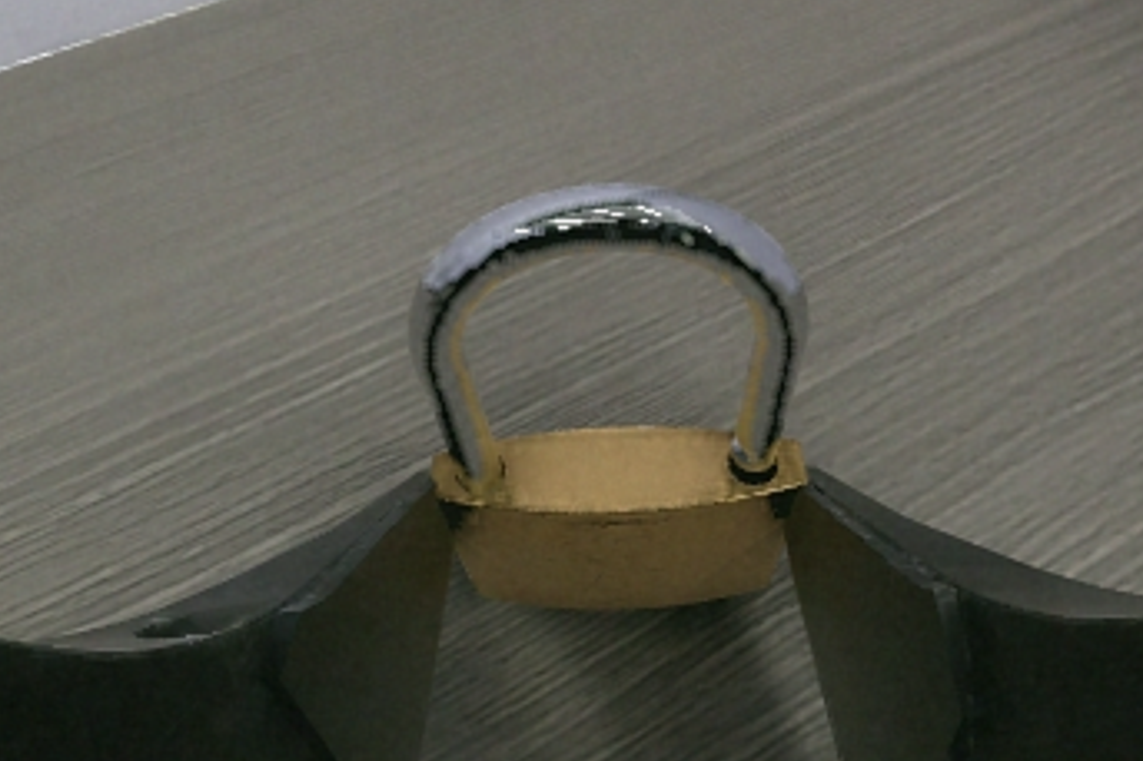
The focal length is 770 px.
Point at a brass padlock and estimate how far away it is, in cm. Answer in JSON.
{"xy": [616, 556], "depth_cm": 14.7}
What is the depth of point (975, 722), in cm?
7.6
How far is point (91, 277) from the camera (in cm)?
21.7
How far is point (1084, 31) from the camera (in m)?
0.262
